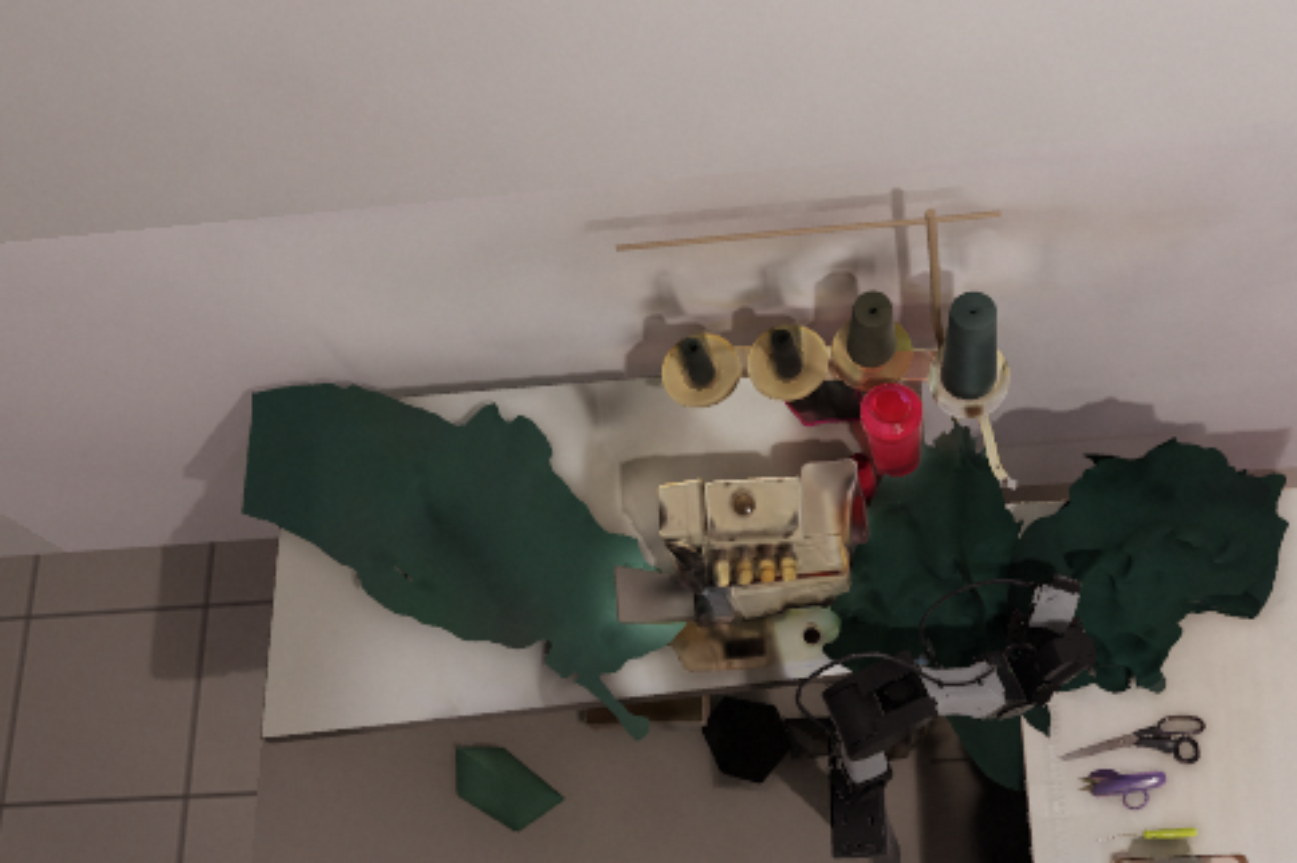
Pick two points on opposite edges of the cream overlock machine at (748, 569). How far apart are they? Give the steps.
True span ≈ 38.0 cm
Opposite edges: (616, 590), (851, 554)
Span in the image = √((851 − 616)² + (590 − 554)²) = 238 px
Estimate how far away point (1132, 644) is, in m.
2.327
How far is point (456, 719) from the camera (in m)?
2.491
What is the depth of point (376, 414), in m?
2.648
